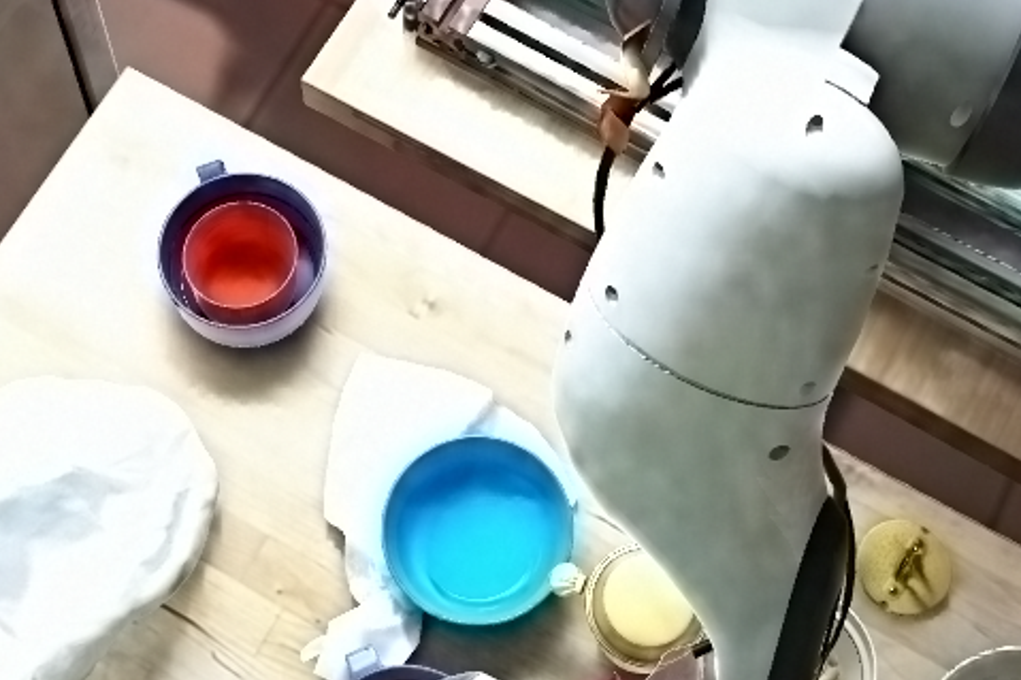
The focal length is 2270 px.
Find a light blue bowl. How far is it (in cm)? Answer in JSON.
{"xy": [448, 519], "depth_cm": 140.0}
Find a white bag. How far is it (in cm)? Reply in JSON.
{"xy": [65, 497], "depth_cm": 131.3}
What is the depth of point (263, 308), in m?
1.416
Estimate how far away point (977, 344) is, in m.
1.520
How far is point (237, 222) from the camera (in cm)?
145.7
